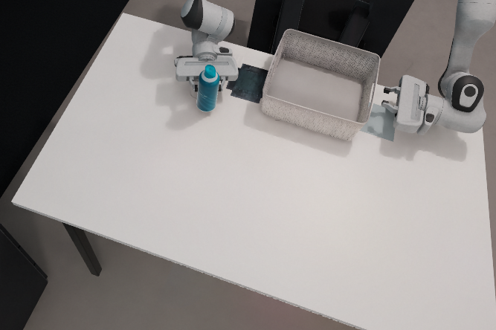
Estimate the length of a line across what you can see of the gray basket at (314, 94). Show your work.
True span ≈ 32.1 cm
Opposite edges: (308, 130), (334, 41)
Span in pixels = √((334 - 308)² + (130 - 41)²) = 93 px
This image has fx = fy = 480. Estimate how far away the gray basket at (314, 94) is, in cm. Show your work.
Depth = focal length × true span / span in pixels = 480 × 32.1 / 93 = 165.7 cm
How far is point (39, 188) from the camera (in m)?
1.412
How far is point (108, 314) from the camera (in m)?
1.922
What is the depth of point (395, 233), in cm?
138.2
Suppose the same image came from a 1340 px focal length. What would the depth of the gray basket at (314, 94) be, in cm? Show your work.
Depth = focal length × true span / span in pixels = 1340 × 32.1 / 93 = 462.5 cm
